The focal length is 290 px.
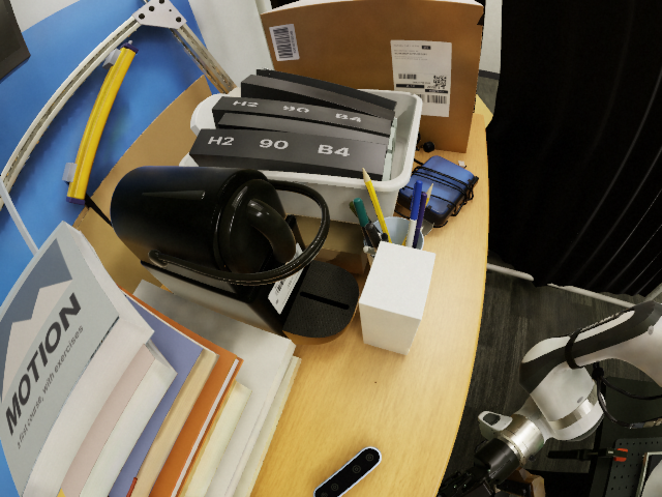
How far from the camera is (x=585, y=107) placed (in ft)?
1.955

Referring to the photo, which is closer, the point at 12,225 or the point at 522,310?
the point at 12,225

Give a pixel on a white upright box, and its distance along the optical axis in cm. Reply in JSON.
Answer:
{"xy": [396, 305], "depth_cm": 24.2}

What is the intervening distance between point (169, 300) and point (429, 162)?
1.580 feet

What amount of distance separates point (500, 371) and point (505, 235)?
2.207ft

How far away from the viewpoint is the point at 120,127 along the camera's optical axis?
54.0cm

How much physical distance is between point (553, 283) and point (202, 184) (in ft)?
5.525

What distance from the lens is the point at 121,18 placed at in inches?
15.97

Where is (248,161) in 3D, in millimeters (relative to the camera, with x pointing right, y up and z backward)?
(-102, 108, -337)

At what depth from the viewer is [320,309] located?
0.331 meters

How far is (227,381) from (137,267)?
1.990ft

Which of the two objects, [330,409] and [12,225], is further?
[12,225]

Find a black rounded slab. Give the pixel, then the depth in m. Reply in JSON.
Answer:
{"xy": [318, 320], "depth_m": 0.323}

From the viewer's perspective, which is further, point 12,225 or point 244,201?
point 12,225

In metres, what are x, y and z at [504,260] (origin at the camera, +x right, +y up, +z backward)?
(0.962, -0.066, -1.402)

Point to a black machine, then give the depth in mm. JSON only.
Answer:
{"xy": [250, 271], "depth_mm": 246}

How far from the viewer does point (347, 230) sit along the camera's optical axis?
39.6 centimetres

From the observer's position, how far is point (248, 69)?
3.067ft

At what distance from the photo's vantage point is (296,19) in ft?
1.324

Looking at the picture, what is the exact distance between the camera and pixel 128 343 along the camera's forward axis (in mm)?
149

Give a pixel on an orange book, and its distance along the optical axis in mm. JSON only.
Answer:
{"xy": [203, 424], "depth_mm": 182}

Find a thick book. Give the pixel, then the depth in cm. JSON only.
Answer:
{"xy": [110, 432], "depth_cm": 12.0}
